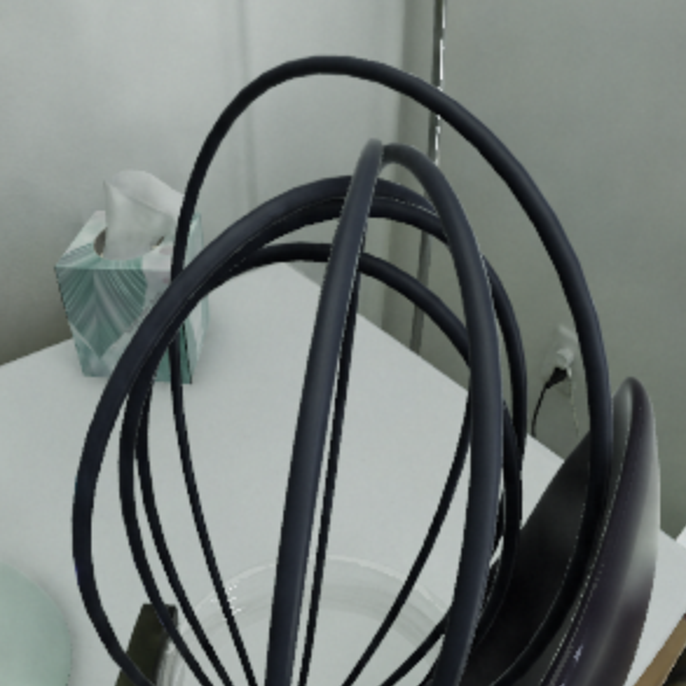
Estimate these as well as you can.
**Camera-to-black whisk at (x=499, y=443) range, in centimeters?**
Looks like 3.3 cm.

**Which is nearer to us in this shot, pixel (x=490, y=675) or pixel (x=263, y=33)?**
Pixel (x=490, y=675) sits closer.

**What's the spatial distance between the black whisk at (x=499, y=443) and pixel (x=532, y=293), in centimeters?**
Just about 96.6 cm.

**Please compute the straight-line distance between pixel (x=19, y=497) and pixel (x=263, y=33). Report lengths in centimeters.**
~68.9 cm

**Check the photo: how much farther is pixel (x=375, y=380) than pixel (x=19, y=497), in centimeters?**
It's 14.5 cm farther away.

**Which is closer: pixel (x=532, y=293), pixel (x=22, y=476)?**
I'd say pixel (x=22, y=476).

**Give me the range from the camera to pixel (x=670, y=232). Report lengths in centimeters.**
I'd estimate 70.6 cm.

